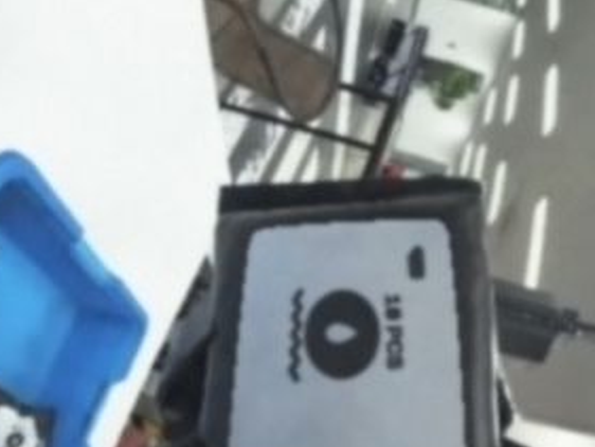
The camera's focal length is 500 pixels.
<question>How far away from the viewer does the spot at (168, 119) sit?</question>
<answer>Maybe 58.5 cm.</answer>
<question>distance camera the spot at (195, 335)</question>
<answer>Close to 14.2 cm.</answer>
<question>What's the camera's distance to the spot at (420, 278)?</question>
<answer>The camera is 12.4 cm from the spot at (420, 278).</answer>
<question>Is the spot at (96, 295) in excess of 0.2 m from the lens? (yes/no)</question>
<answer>yes</answer>
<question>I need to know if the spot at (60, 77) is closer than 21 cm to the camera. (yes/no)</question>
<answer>no</answer>
